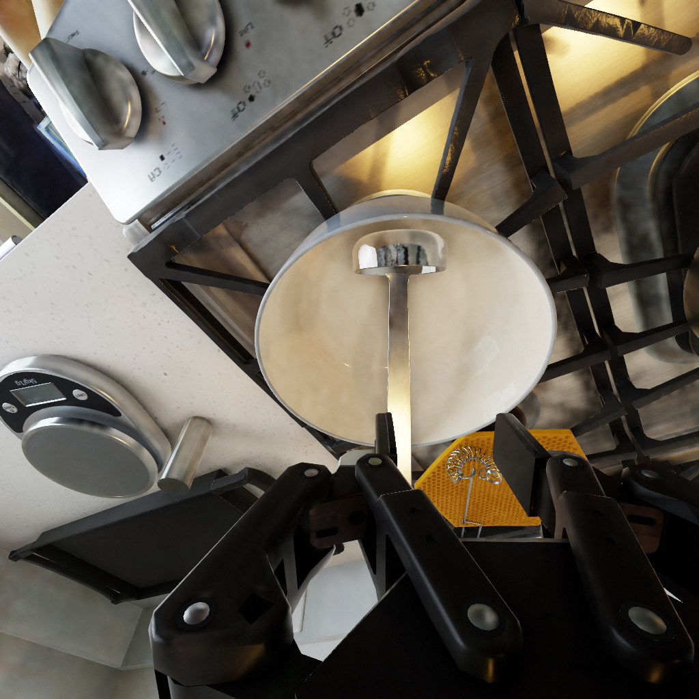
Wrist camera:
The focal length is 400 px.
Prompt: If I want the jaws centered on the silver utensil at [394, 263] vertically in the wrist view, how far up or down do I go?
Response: 68 millimetres up

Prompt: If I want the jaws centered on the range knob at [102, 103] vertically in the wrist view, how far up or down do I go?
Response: 158 millimetres up

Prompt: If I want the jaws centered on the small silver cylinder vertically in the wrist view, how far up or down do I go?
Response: 141 millimetres down

